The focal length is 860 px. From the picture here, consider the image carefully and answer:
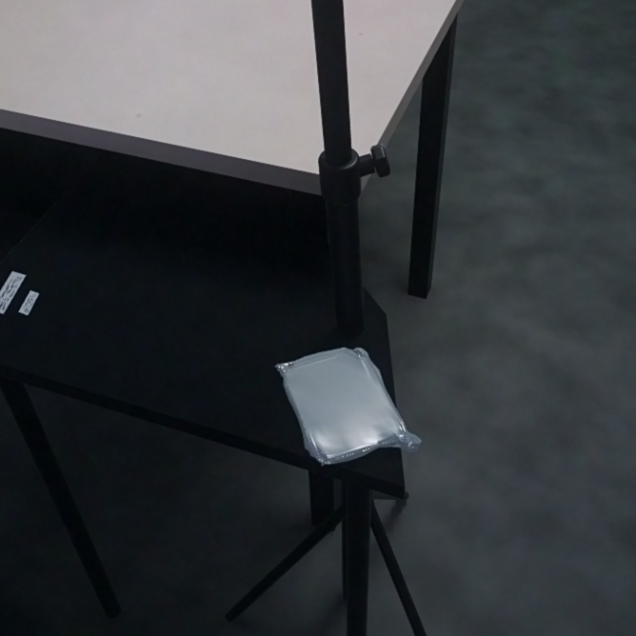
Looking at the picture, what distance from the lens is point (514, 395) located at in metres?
1.57

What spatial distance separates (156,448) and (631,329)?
0.93 meters

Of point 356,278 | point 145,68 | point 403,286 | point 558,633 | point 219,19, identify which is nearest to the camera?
point 356,278

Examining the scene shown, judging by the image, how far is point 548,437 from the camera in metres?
1.50

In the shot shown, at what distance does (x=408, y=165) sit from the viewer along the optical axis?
206.4 centimetres

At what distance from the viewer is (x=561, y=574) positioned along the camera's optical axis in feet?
4.35

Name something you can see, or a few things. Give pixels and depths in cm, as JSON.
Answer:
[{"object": "plastic-wrapped packet", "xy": [347, 426], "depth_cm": 73.7}]

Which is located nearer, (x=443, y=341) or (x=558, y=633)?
(x=558, y=633)

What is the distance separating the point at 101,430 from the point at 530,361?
0.81 m

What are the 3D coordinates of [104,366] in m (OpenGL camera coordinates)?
(-0.202, -0.045, -0.812)

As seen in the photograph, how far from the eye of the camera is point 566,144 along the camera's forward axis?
2.11 metres

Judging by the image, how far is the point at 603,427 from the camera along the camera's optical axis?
4.976 feet

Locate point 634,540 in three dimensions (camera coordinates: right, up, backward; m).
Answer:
(0.504, -0.354, -1.362)

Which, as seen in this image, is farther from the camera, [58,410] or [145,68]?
[58,410]

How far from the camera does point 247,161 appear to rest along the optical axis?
83.0 centimetres

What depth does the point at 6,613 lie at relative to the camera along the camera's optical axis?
130.5cm

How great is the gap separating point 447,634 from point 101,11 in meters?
0.98

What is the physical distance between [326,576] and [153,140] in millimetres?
771
